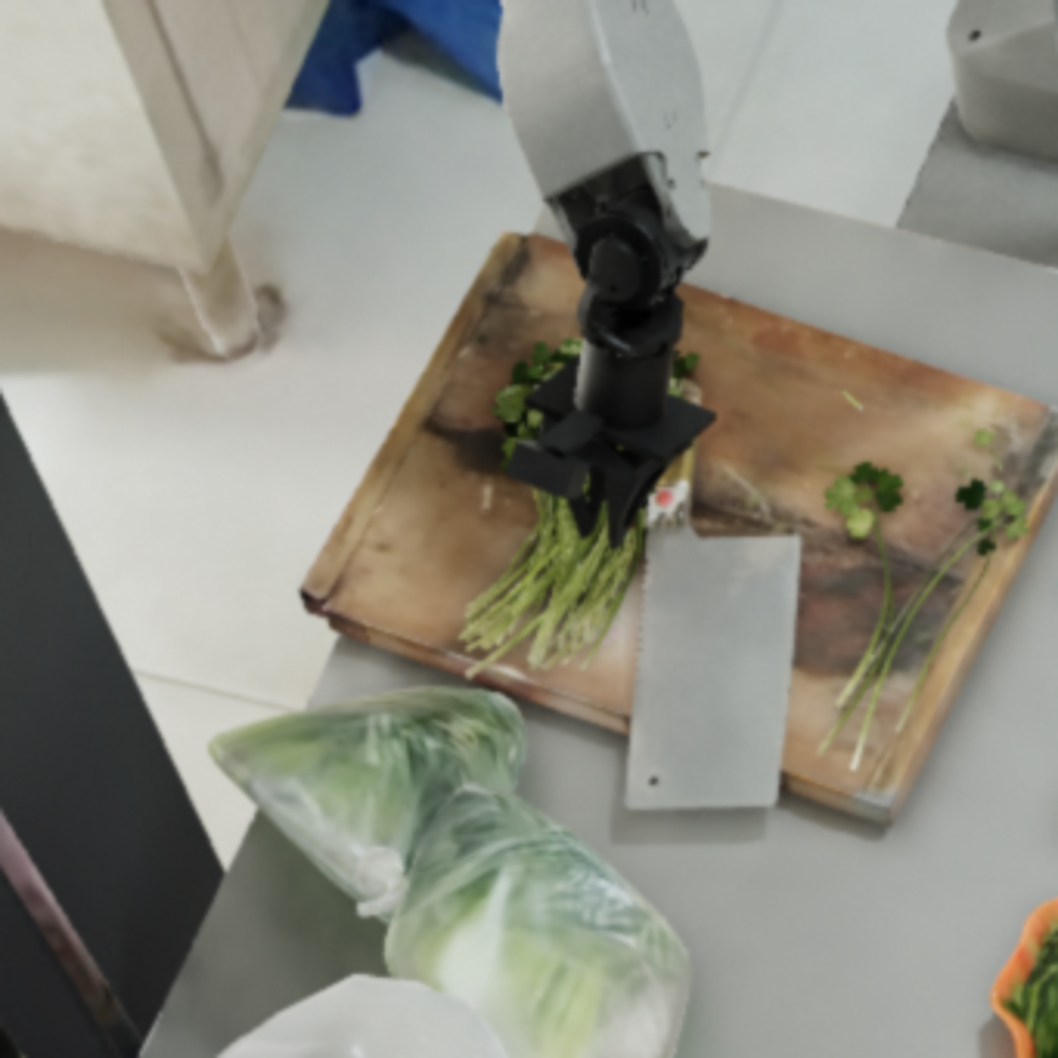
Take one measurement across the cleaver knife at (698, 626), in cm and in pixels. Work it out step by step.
Real span ≈ 9.7 cm
Endpoints: (642, 622), (793, 633)
Span in pixels = √((793 − 642)² + (633 − 622)²) = 151 px
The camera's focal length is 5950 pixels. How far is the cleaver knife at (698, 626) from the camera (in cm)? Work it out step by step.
Depth = focal length × real span / span in pixels = 5950 × 9.7 / 151 = 382.2 cm
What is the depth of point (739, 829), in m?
3.712
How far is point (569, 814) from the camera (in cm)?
373.7
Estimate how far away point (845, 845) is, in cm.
369.4
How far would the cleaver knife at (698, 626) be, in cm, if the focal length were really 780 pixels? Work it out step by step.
Depth = focal length × real span / span in pixels = 780 × 9.7 / 151 = 50.1 cm
